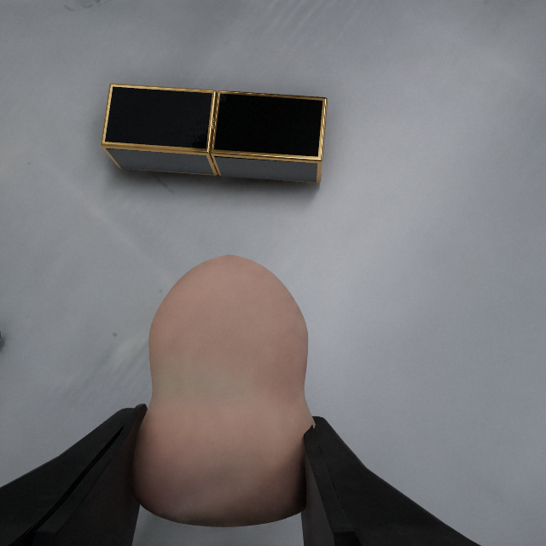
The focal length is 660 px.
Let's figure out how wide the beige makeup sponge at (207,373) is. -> 3.1 cm.
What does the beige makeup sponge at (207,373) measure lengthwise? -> 5.2 cm.
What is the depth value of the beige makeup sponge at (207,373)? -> 12.5 cm.
